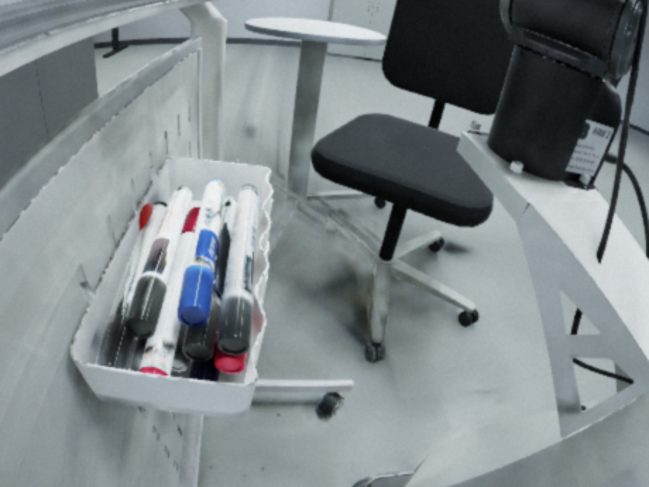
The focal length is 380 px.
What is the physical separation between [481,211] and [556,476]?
57.1 centimetres

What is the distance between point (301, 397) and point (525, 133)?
803 mm

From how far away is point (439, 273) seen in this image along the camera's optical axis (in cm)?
129.5

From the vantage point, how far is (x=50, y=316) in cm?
12.1

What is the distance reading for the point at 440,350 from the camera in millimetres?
1026

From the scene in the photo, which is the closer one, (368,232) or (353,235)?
(353,235)

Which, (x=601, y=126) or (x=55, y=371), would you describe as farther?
(x=601, y=126)

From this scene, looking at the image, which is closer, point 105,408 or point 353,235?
point 105,408

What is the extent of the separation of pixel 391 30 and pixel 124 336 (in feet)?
3.724

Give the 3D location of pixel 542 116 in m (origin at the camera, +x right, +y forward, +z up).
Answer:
(0.145, 0.214, 0.085)

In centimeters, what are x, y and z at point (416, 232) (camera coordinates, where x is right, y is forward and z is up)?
(36.7, 147.4, 4.5)

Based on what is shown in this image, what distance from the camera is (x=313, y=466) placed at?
729 mm

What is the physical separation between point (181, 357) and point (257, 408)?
0.735 m

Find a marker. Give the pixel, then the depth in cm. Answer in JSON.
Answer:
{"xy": [167, 229], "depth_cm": 21.1}

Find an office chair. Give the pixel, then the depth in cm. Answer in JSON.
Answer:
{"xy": [464, 28], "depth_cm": 91.5}

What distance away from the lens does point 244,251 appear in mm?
203

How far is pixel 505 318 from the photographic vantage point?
115.5 cm

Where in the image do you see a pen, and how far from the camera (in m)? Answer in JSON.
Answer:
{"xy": [206, 239], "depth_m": 0.202}

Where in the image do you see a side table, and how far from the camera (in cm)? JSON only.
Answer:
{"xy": [299, 178], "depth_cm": 133.4}

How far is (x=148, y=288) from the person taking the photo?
16.8 centimetres

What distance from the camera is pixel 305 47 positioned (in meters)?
1.050
